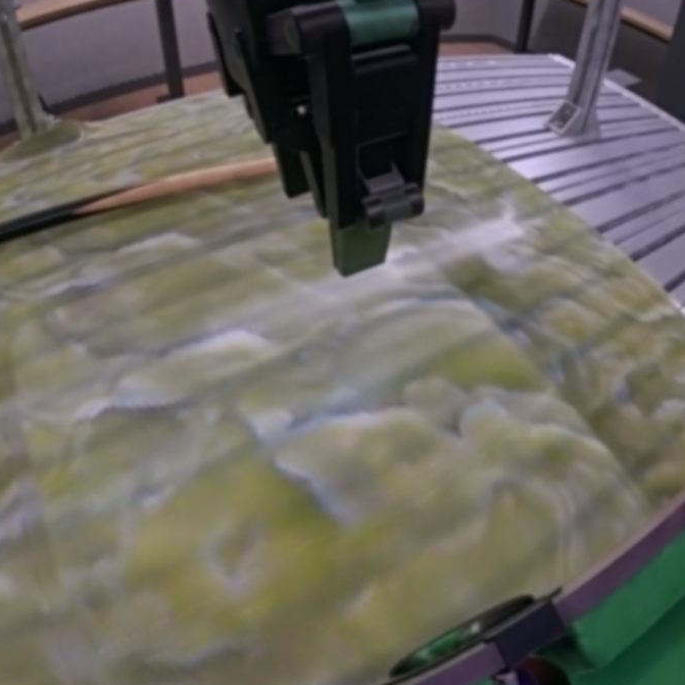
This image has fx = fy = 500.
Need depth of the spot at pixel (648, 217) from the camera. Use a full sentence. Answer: The distance between the camera and the spot at pixel (648, 217) comes out to 0.428 m.
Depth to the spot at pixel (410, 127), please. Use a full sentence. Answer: From where the picture was taken, the spot at pixel (410, 127) is about 0.126 m away.
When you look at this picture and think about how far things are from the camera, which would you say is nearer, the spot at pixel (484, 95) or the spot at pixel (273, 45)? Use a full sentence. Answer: Between the spot at pixel (484, 95) and the spot at pixel (273, 45), the one more in the foreground is the spot at pixel (273, 45).
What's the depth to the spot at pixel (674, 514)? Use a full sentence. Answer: As far as I can tell, the spot at pixel (674, 514) is 0.153 m from the camera.
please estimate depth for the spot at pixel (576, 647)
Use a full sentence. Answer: In camera coordinates, the spot at pixel (576, 647) has a depth of 0.123 m.
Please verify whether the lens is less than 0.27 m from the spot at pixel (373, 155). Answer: yes
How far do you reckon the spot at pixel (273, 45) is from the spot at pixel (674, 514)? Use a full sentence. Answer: Between the spot at pixel (273, 45) and the spot at pixel (674, 514), the distance is 0.203 m.
